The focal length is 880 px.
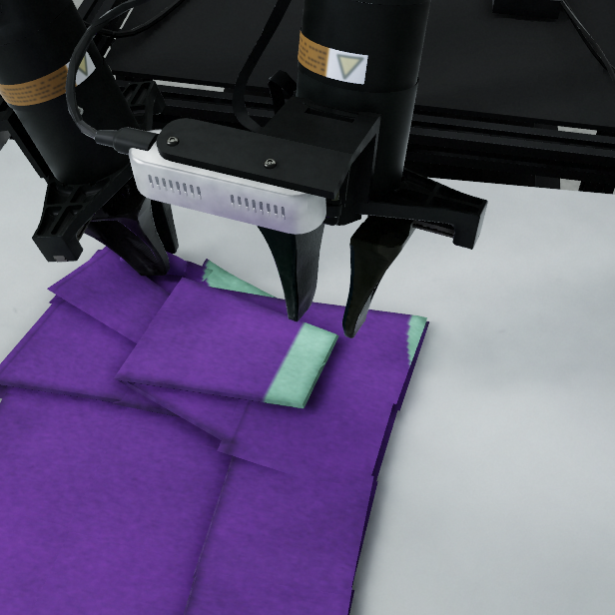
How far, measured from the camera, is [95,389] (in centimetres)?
52.1

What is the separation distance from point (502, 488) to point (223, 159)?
249 millimetres

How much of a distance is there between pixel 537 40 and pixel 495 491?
1.752 ft

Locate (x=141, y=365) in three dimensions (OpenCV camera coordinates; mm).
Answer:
(-98, 34, 523)

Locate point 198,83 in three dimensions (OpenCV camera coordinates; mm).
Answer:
(-100, -205, 810)

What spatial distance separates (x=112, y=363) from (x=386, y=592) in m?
0.210

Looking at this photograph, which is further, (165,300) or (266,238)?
(165,300)

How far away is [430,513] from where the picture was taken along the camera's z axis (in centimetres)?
48.1

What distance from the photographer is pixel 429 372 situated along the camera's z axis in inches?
21.41

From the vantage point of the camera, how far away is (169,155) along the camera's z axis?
1.231 ft

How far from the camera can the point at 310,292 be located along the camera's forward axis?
1.625 feet

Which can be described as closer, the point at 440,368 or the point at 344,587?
the point at 344,587

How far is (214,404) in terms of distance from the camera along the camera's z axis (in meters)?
0.509

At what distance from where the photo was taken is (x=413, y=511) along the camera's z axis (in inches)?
18.96

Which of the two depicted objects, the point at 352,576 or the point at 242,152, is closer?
the point at 242,152

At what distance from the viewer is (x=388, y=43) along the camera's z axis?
385 millimetres

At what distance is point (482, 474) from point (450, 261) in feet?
0.550
